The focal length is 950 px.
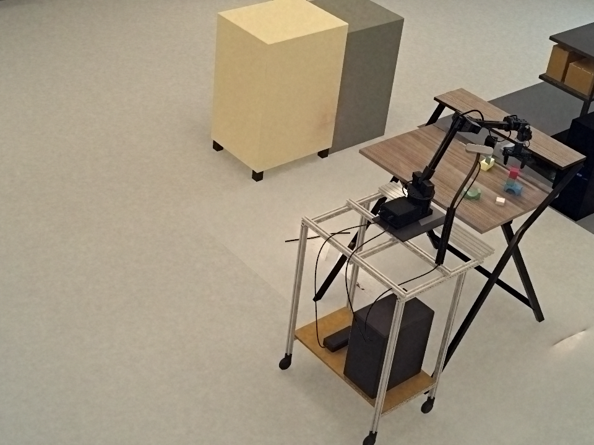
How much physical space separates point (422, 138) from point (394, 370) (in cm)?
99.4

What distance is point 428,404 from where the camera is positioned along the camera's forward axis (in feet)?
11.582

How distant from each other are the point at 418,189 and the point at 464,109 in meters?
0.614

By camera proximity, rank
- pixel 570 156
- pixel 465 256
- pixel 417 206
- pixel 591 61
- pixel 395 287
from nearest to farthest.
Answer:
pixel 395 287, pixel 417 206, pixel 570 156, pixel 465 256, pixel 591 61

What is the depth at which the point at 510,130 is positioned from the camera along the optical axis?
331.5 cm

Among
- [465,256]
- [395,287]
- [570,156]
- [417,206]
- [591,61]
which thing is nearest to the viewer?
[395,287]

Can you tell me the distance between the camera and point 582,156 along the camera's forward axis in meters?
3.552

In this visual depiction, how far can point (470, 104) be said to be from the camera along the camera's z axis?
380.8 cm

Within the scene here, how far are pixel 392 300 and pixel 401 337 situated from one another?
5.88 inches

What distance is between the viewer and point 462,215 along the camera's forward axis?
3382mm

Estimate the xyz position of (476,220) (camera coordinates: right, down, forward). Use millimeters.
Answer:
(639, -8, 3365)

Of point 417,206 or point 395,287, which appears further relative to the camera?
point 417,206

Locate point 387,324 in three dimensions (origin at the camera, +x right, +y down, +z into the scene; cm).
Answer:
(30.8, 34.8, 323.3)

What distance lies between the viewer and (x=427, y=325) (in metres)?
3.333

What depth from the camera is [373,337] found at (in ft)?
10.580

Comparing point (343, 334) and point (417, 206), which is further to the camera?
point (343, 334)

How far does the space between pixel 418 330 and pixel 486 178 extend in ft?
2.252

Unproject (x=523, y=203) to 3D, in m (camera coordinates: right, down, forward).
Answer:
(0.834, -0.072, 3.489)

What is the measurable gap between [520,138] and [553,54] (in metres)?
1.675

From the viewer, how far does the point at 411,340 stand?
3308 millimetres

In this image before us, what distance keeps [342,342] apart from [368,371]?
0.819ft

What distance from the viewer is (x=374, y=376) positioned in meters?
3.290

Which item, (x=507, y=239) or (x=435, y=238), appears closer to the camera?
(x=507, y=239)
